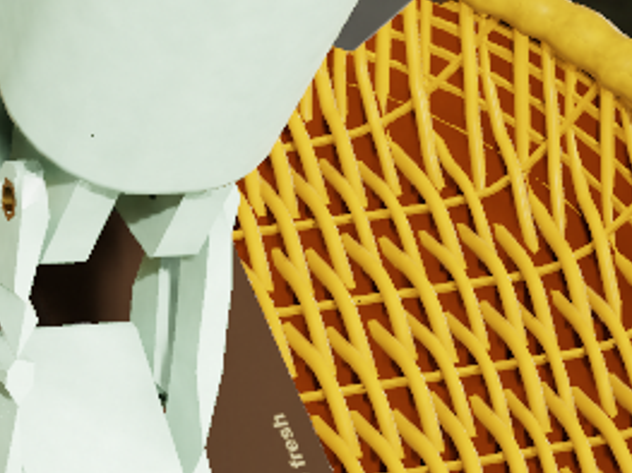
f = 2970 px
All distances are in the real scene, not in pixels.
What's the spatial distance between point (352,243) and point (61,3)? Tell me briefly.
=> Roughly 20.9 centimetres in a straight line.
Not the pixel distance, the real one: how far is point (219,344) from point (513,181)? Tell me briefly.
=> Estimated: 17.6 centimetres.
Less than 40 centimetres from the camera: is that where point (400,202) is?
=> no
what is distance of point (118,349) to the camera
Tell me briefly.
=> Somewhere near 43.5 centimetres.
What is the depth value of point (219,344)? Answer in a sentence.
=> That's 42.2 centimetres.
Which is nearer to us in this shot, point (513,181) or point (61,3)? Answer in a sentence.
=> I'd say point (61,3).
